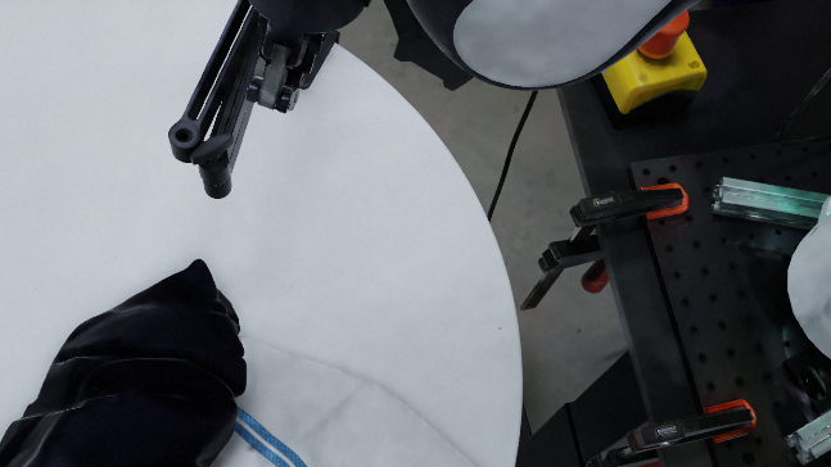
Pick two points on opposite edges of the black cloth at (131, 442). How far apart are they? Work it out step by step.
Actual span ≈ 18.2 cm
Endpoints: (19, 419), (212, 460)
Apparent span = √((212 − 19)² + (460 − 419)²) = 197 px
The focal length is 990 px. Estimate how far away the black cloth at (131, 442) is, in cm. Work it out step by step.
Distance from the camera = focal length × actual span ÷ apparent span = 990 × 18.2 ÷ 197 = 91.5 cm
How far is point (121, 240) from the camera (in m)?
1.009
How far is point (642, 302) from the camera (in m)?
0.859
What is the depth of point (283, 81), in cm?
56.0
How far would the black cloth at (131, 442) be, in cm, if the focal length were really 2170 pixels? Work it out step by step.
Distance from the camera = focal length × actual span ÷ apparent span = 2170 × 18.2 ÷ 197 = 200.5 cm
